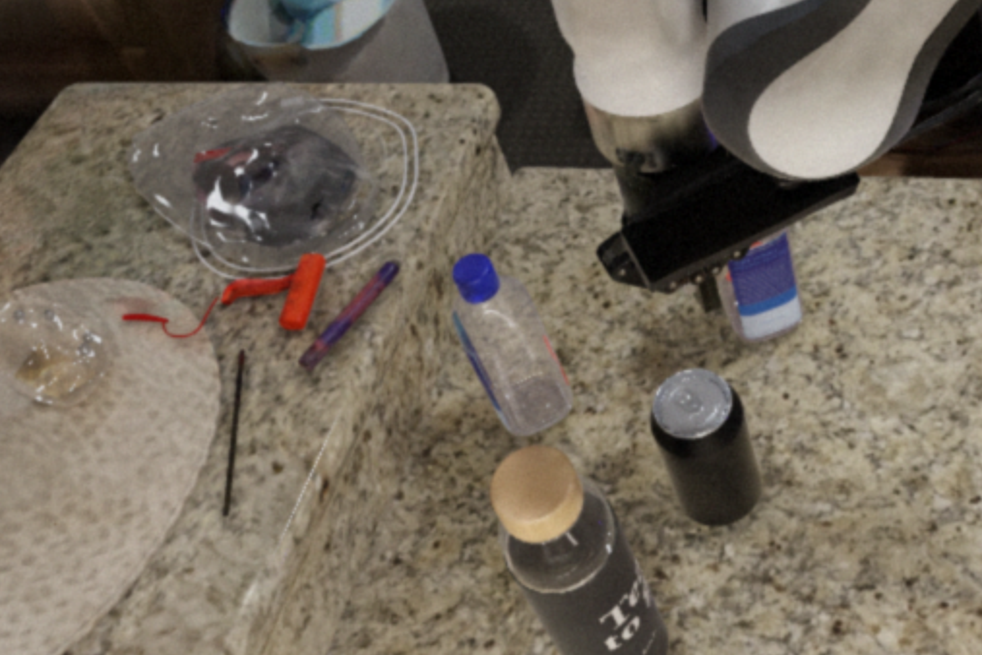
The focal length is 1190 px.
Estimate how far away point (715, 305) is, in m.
0.84
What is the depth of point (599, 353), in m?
1.01
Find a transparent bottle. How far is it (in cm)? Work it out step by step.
Position in the image: (523, 384)
Edge pixels: (476, 374), (549, 338)
Span in the image = sqrt((549 - 476)**2 + (374 - 338)**2) = 81 px
Real span ~ 6.1 cm
Depth = focal length * real span / span in the image = 1190 * 6.1 / 81 = 89.6 cm
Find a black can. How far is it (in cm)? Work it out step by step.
Position in the image: (729, 487)
Edge pixels: (662, 462), (749, 433)
Span in the image = sqrt((749 - 662)**2 + (462 - 433)**2) = 92 px
Real span ~ 6.4 cm
Depth = focal length * real span / span in the image = 1190 * 6.4 / 92 = 82.8 cm
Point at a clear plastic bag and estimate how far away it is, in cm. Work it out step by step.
Position in the image: (204, 179)
Edge pixels: (166, 219), (354, 137)
Span in the image = sqrt((354 - 166)**2 + (219 - 137)**2) = 205 px
Real span ~ 17.6 cm
Depth = focal length * real span / span in the image = 1190 * 17.6 / 205 = 102.2 cm
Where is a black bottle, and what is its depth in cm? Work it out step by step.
Position in the image: (603, 619)
Edge pixels: (541, 623), (638, 564)
Span in the image = sqrt((638 - 541)**2 + (623 - 564)**2) = 114 px
Real span ~ 6.9 cm
Depth = focal length * real span / span in the image = 1190 * 6.9 / 114 = 72.0 cm
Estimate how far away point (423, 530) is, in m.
0.93
